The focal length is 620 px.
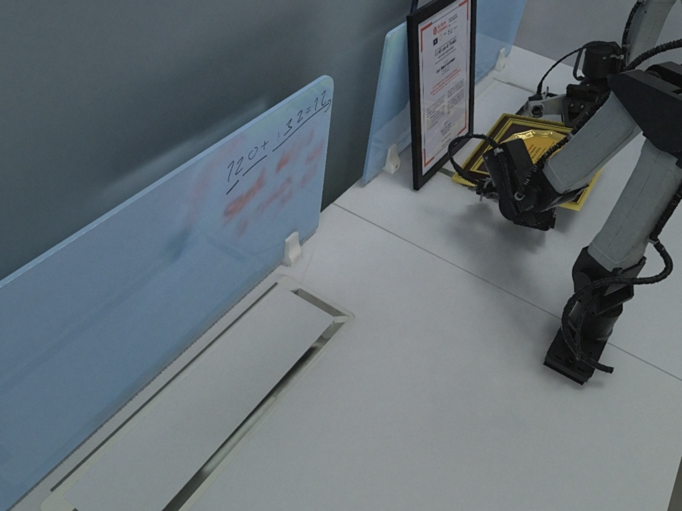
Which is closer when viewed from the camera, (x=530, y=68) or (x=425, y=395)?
(x=425, y=395)

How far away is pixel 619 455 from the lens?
2.786ft

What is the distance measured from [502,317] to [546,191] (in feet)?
0.715

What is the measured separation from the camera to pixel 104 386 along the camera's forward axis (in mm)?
759

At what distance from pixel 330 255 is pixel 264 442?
0.362 metres

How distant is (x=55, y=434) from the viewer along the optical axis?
28.30 inches

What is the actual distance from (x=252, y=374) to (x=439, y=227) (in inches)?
18.32

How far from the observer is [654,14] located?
1.260 meters

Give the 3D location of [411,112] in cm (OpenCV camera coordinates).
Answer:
(12.8, -25.7, 111.7)

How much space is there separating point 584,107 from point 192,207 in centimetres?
92.8

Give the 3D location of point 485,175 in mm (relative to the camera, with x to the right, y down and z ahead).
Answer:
(286, -157, 1225)

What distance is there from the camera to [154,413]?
2.687ft

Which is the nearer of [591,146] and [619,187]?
[591,146]

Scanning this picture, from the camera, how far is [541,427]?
2.846ft

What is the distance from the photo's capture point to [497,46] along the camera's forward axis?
5.071ft

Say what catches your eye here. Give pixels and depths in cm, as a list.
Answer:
- blue divider (128, 277): 69.9 cm
- black framed certificate (445, 68): 117.2 cm

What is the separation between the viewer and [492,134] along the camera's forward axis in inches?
52.51

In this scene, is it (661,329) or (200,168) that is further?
(661,329)
